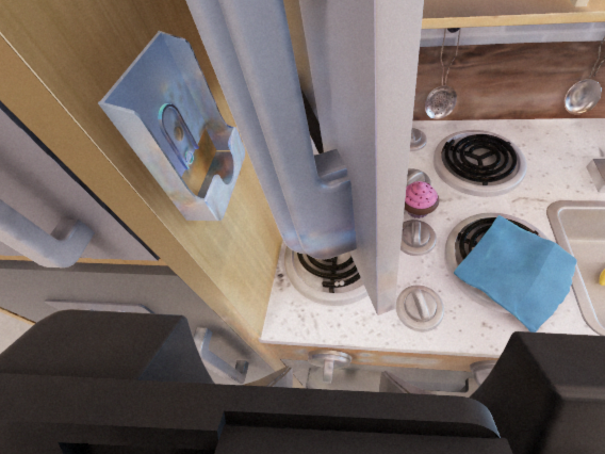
Relative to the gripper, how far over to the left or right is the stove knob seen at (415,302)?
[1] left by 8.2 cm [2] right by 8.2 cm

2

Left/right offset of the blue cloth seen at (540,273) with respect to the end effector?
[1] right by 21.8 cm [2] left by 21.8 cm

1

Determine the displacement, expressed in the gripper frame, that brings the fingertips to pixel (75,182).
[1] right by 14.2 cm / up by 6.4 cm / forward by 6.5 cm [2] left by 14.2 cm / down by 6.4 cm / forward by 6.5 cm [3] right by 14.2 cm / down by 6.4 cm / forward by 6.5 cm [4] left by 14.2 cm / up by 6.4 cm / forward by 6.5 cm

4

Need to align with pixel (48,231): what's my horizontal and vertical correction?
[1] left by 19.7 cm / up by 1.8 cm [2] right by 19.7 cm / up by 1.8 cm

1

Please estimate how far the blue cloth lies ahead of the gripper tips along its pointing axis.
[1] 38.0 cm [2] 21.3 cm

2

What advance is still needed to bring the fingertips level with the stove knob seen at (415,302)?
[1] 11.7 cm [2] 20.5 cm [3] 6.6 cm [4] 3.8 cm

2

How far should I advance the hand so its fingertips are level with pixel (431,195)?
[1] 14.7 cm [2] 63.6 cm [3] 7.1 cm [4] 30.6 cm

4

